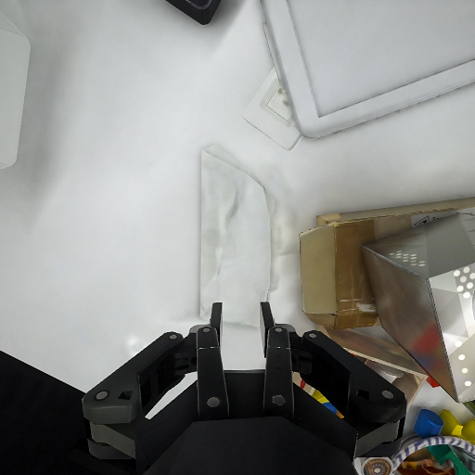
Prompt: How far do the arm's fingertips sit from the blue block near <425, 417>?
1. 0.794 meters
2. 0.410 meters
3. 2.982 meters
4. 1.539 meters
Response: 2.

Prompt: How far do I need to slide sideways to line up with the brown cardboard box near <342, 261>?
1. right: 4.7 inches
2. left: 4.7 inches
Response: 1.

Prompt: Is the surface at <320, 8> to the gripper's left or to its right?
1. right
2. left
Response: 1.

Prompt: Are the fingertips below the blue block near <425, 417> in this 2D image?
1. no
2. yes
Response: 1.

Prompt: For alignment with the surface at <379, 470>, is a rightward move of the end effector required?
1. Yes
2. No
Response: 1.

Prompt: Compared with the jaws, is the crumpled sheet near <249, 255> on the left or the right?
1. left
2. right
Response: 2.

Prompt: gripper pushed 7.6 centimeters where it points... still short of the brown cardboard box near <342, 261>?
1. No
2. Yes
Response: 2.

